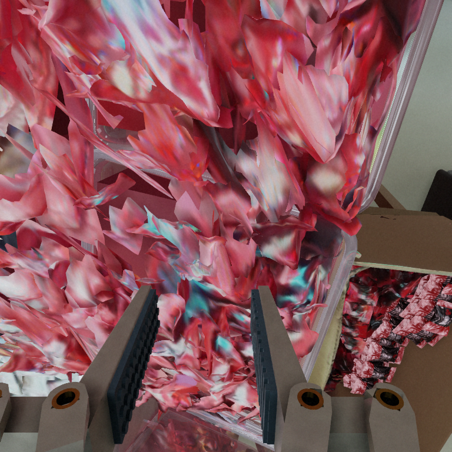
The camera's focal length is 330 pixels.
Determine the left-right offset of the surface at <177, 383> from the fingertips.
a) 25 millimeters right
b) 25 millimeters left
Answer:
b) 25 millimeters left
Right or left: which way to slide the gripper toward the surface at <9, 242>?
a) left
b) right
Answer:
a) left
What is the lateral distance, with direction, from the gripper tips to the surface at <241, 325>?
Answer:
19 millimeters right
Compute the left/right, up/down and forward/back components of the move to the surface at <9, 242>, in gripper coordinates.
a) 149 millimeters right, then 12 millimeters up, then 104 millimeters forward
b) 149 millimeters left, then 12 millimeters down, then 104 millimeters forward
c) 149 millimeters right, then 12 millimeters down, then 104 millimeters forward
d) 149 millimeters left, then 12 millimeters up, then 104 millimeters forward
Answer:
b) 149 millimeters left, then 12 millimeters down, then 104 millimeters forward
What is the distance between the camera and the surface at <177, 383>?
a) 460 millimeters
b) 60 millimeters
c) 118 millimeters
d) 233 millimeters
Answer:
d) 233 millimeters
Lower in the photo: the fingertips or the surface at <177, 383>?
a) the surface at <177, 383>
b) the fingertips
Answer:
a) the surface at <177, 383>
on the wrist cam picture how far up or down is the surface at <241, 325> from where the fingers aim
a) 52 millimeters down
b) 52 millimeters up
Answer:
a) 52 millimeters down
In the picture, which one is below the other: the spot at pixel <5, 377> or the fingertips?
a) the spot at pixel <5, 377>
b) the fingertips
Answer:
a) the spot at pixel <5, 377>
